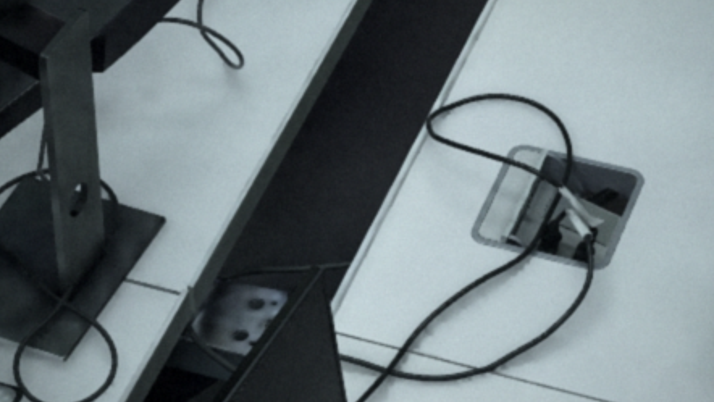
Could you work out the distance between the point at (509,138) and the point at (682,25) in m? -> 0.28
I want to know how far the point at (682,25) is from the camera. Measure in m. -> 3.29
depth from camera for the point at (509,138)
Measure in m. -> 3.17
Depth to the point at (99,26), please. Measure in m. -> 2.96
Please determine how far apart the point at (215,71) and the point at (525,36) are. Measure in m. -> 0.37
Report the depth value at the point at (525,36). Measure in m. -> 3.29
Estimate how far the point at (99,26) lies from the point at (475,218) in the physical scene. Measure in m. -> 0.47
